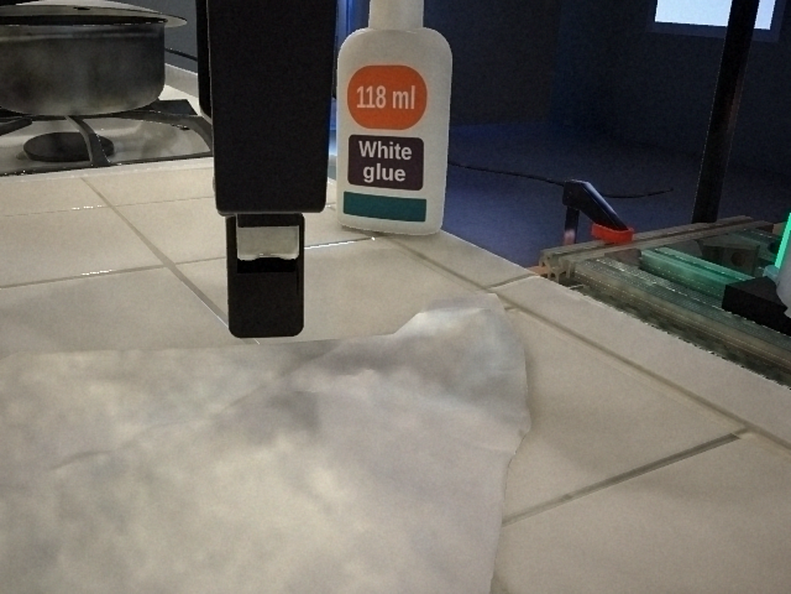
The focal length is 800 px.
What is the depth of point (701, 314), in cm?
55.9
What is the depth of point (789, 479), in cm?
22.0
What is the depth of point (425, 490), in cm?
19.7
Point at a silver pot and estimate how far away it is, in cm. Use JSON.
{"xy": [58, 73], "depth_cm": 59.1}
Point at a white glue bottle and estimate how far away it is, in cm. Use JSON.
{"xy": [376, 105], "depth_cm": 39.8}
